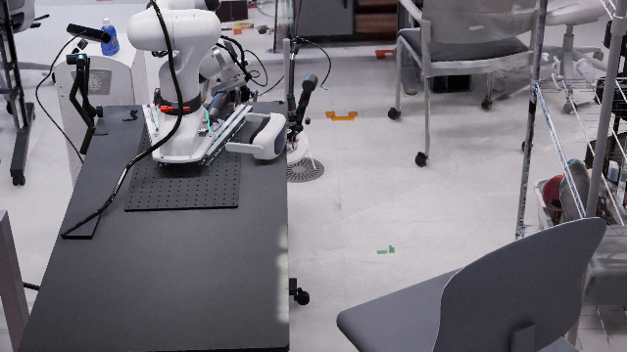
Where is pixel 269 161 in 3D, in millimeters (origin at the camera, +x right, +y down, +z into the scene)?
(-127, -41, 2920)

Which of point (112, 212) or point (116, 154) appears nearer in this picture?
point (112, 212)

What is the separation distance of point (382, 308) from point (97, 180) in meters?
0.880

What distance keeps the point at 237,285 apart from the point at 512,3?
2150 millimetres

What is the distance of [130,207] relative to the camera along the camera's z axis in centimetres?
270.3

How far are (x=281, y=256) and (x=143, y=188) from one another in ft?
1.672

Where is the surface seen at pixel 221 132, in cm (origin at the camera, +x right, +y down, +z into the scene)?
(-27.2, -13.0, 298.9)

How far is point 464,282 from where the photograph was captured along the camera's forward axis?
218.5 centimetres

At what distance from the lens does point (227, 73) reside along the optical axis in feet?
11.488

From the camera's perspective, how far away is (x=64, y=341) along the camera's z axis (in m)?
2.243

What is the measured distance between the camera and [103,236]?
260.4 cm

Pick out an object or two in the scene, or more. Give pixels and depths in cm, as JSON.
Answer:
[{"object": "white headset", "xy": [273, 136], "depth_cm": 288.4}]

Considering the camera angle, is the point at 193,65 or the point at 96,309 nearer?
the point at 96,309

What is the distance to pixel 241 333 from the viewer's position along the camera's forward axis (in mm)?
2255

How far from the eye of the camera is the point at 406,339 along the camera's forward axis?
2.634 m

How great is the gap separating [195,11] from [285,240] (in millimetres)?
684

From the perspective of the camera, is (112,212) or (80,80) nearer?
(112,212)

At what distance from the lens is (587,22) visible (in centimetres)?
477.3
